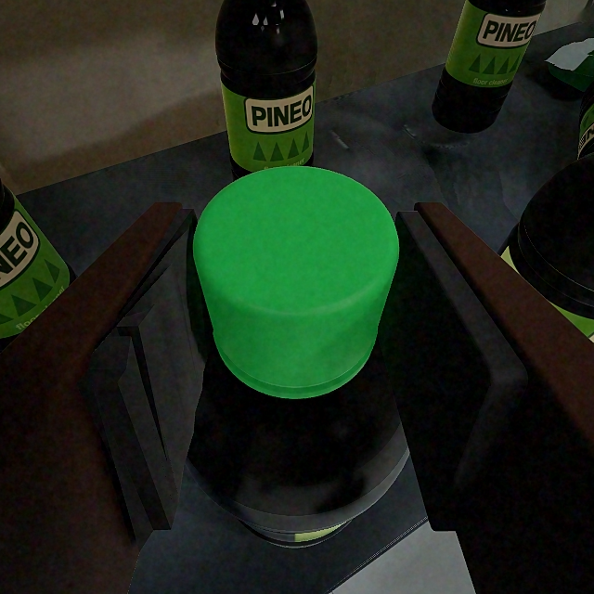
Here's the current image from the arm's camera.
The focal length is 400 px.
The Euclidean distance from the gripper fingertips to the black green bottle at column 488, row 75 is 39.9 centimetres.
